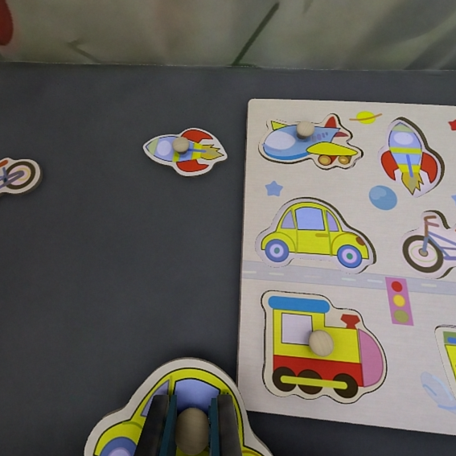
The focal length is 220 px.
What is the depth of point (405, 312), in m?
0.135
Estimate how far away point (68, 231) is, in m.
0.165
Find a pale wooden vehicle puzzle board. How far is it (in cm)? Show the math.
Pixel: (433, 244)
Edge pixels: (375, 426), (388, 103)
Size in pixels = √((388 - 375)² + (426 - 103)²) = 323 px
Real size ≈ 22.3 cm
Depth = focal length · real size / size in pixels = 220 · 22.3 / 323 = 15.2 cm
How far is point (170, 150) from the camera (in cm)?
18.0
